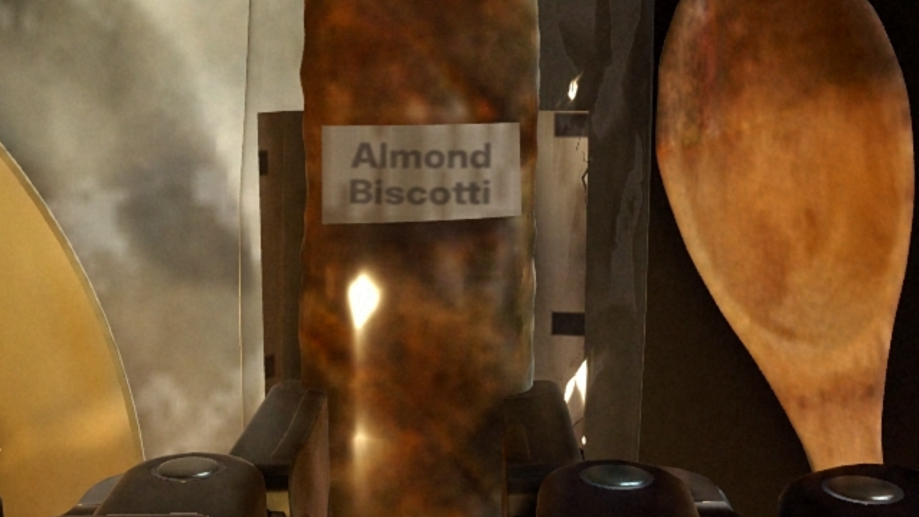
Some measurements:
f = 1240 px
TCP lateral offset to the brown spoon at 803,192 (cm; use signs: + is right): +7.1
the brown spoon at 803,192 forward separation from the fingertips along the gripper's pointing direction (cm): 10.1
